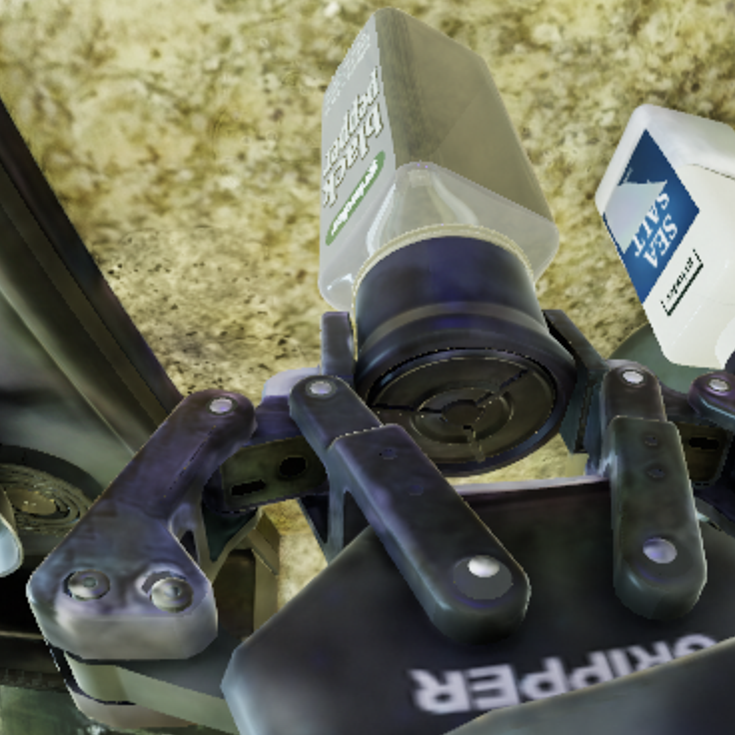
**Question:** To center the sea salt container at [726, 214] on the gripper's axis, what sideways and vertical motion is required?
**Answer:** 146 mm to the right / 12 mm up

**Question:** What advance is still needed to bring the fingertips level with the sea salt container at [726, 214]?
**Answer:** ~92 mm

